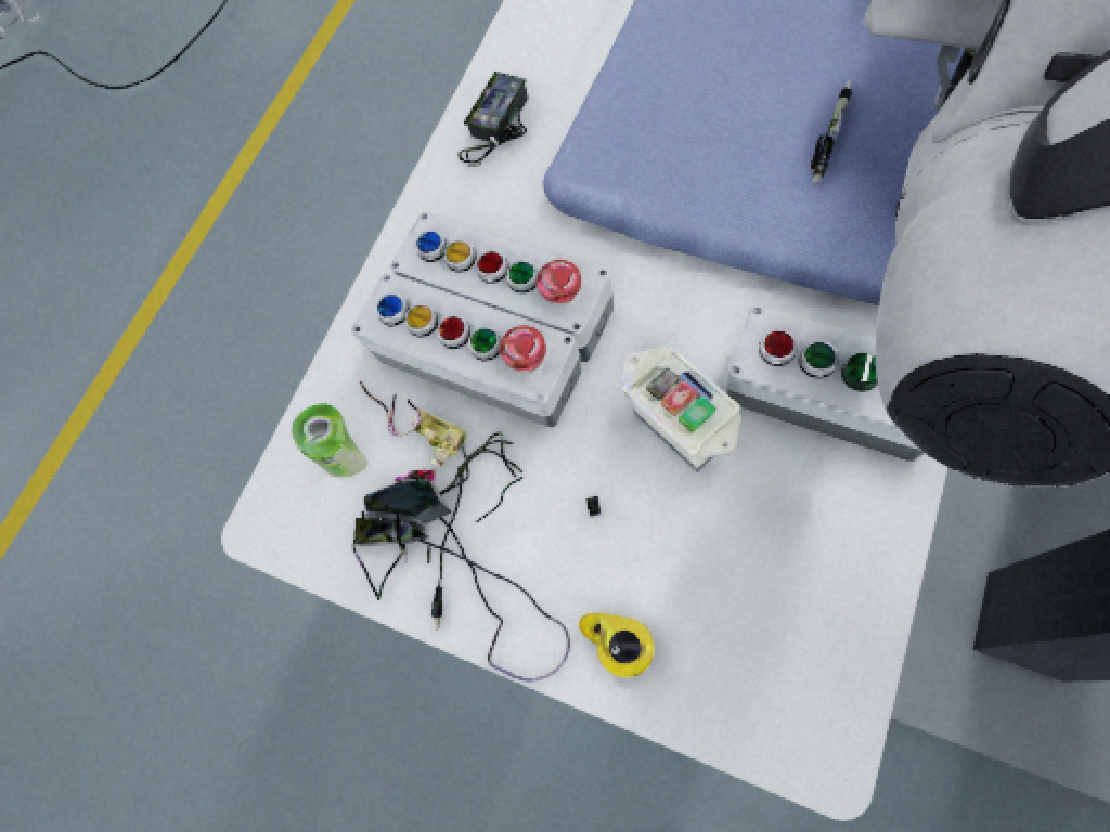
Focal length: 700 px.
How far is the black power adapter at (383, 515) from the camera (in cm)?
62.5
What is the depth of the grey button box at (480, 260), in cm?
68.7
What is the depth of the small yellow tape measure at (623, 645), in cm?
53.2
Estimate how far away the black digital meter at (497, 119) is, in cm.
79.4
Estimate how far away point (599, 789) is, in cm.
123.9
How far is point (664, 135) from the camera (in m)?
0.705
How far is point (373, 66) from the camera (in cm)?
196.2
